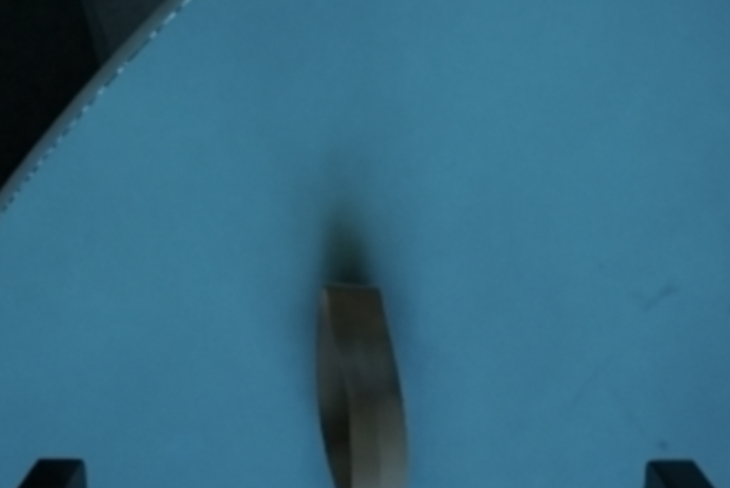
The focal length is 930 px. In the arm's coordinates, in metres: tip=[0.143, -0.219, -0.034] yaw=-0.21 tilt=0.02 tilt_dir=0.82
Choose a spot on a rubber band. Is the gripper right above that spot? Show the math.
Rubber band: at (370, 444)
Spot straight below the gripper: (361, 374)
Error right in the picture ≈ 0.002 m
Error up in the picture ≈ -0.014 m
Picture right, in the arm's axes = (cos(yaw), sin(yaw)) = (cos(-0.21), sin(-0.21)) = (0.978, -0.208)
Picture up, in the arm's axes = (-sin(yaw), cos(yaw)) = (0.208, 0.978)
Move = error right · picture right + error up · picture up = 0.002 · (0.978, -0.208) + (-0.014) · (0.208, 0.978) = (-0.001, -0.014) m
New position = tip + move = (0.143, -0.219) + (-0.001, -0.014) = (0.142, -0.233) m
Length of the move = √((-0.001)² + (-0.014)²) = 0.014 m
Lined up (within 0.02 m)? 0.014 < 0.02, so yes
